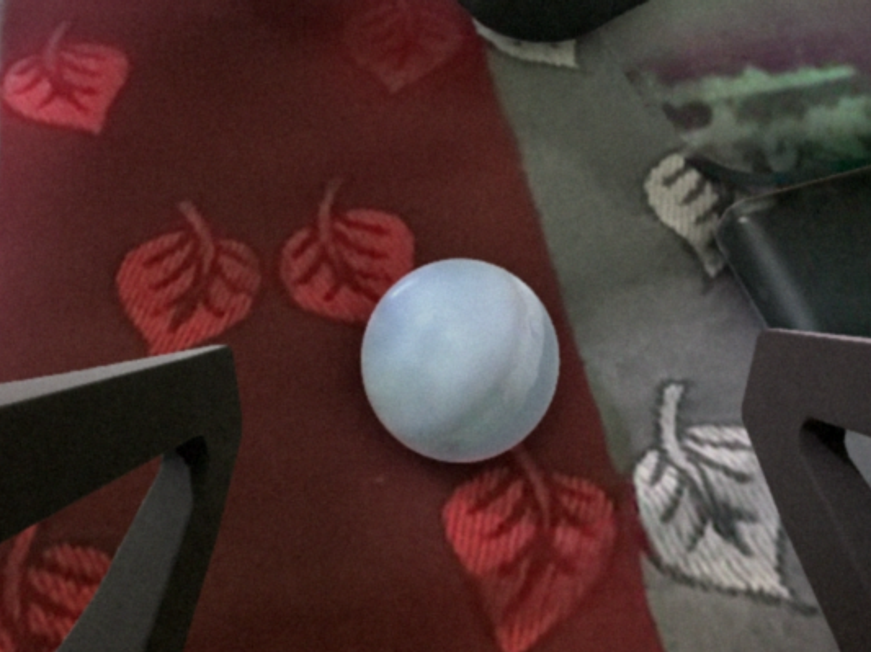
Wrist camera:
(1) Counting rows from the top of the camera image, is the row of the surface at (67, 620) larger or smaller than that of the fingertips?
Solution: Larger
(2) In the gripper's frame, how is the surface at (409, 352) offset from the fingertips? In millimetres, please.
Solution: Left 15 mm, down 33 mm, forward 73 mm
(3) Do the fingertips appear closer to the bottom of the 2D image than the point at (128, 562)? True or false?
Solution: False
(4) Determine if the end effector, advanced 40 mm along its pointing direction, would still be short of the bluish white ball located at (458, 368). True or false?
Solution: True
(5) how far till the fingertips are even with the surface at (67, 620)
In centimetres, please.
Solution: 4.6 cm
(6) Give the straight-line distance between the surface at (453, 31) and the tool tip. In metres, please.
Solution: 0.229 m
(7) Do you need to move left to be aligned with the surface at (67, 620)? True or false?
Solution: True
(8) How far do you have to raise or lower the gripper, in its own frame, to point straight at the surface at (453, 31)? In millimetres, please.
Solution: Up 42 mm
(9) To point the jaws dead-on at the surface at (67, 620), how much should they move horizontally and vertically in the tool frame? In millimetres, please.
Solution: Left 108 mm, down 101 mm
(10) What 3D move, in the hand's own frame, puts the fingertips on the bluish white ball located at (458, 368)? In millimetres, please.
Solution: Left 2 mm, down 35 mm, forward 68 mm
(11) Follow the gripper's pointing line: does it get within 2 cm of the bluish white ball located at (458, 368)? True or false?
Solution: False
